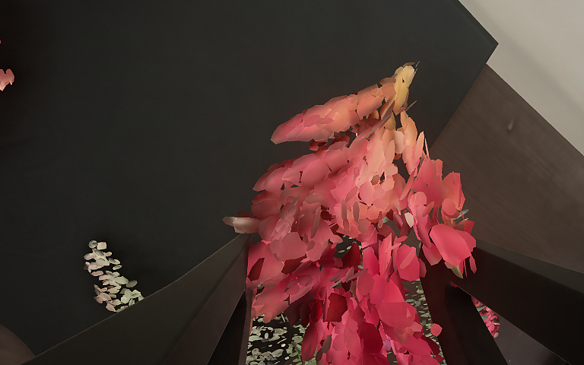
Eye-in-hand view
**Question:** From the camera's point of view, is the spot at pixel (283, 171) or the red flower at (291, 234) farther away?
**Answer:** The spot at pixel (283, 171).

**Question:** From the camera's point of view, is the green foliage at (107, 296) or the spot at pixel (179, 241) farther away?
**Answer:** The spot at pixel (179, 241).

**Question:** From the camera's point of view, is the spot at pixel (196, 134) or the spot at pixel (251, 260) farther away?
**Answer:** The spot at pixel (196, 134).

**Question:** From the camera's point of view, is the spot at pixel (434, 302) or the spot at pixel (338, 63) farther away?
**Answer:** The spot at pixel (338, 63).

